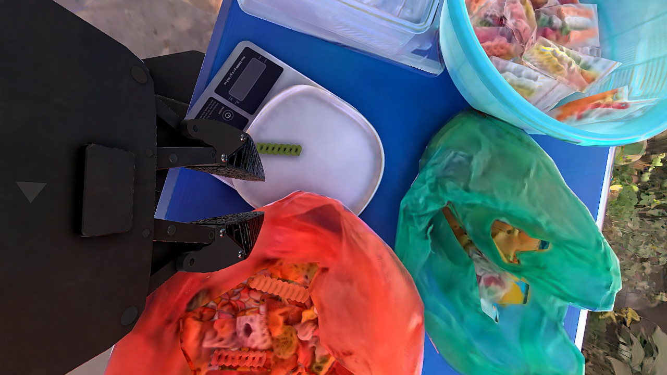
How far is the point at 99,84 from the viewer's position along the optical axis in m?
0.055

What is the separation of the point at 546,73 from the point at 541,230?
0.185 meters

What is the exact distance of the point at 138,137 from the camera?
0.065m

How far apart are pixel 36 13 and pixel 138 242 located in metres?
0.054

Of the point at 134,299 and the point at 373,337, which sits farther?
the point at 373,337

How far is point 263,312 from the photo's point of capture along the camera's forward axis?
0.237 meters

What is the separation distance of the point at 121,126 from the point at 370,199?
22.0cm

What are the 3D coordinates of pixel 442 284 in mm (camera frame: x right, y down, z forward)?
(127, 113, 268)

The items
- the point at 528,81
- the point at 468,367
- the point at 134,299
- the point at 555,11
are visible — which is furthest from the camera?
the point at 555,11

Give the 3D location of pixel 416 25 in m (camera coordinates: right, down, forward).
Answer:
(0.087, -0.169, 0.239)

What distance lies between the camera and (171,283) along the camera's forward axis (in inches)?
8.83

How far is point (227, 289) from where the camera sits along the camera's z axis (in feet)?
0.713

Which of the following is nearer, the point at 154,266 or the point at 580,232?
the point at 154,266

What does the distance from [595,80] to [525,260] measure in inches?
9.40

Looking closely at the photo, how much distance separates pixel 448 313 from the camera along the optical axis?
21.7 centimetres

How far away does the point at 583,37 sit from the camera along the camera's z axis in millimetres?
293

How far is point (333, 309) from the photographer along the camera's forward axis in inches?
6.94
